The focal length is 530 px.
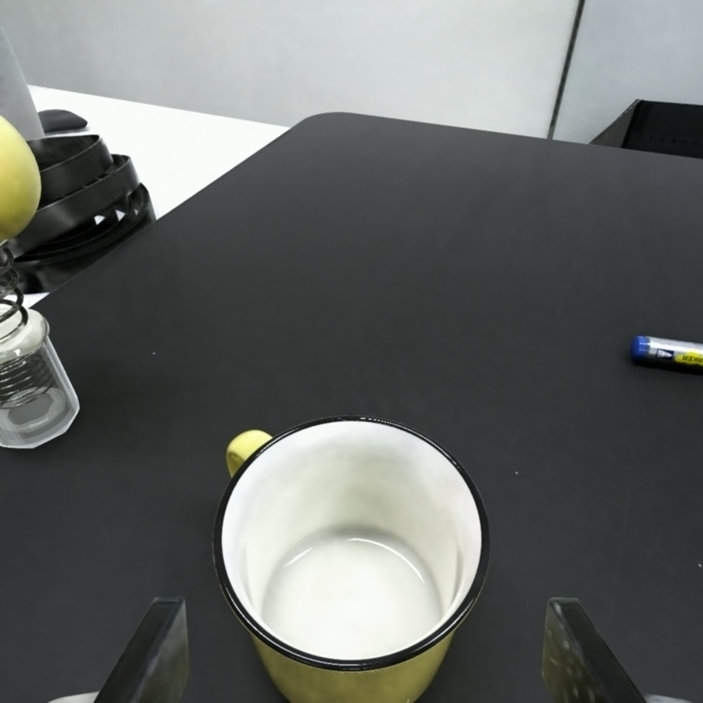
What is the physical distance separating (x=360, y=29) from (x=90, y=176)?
1088 millimetres

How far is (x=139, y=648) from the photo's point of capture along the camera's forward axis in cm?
10.8

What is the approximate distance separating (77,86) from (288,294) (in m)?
1.570

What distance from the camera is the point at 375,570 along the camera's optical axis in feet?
0.826

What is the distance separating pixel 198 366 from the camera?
373 millimetres

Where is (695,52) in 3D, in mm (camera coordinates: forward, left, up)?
(1216, -783, 681)

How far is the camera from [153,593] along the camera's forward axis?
0.254 meters

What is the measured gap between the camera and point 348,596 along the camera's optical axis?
9.51 inches

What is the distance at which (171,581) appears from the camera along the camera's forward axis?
25.9cm

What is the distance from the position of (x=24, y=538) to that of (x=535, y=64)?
1.437 metres

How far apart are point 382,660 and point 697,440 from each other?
0.265 m

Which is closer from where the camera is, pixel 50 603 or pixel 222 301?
pixel 50 603

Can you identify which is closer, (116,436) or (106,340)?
(116,436)

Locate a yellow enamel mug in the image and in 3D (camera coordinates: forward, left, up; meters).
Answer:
(386, 563), at (0.254, -0.017, -0.101)

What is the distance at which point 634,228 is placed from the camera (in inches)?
20.47

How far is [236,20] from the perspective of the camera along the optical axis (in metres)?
1.382

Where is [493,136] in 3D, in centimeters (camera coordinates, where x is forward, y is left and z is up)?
(70.9, -18.9, 28.5)

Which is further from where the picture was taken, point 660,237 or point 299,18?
point 299,18
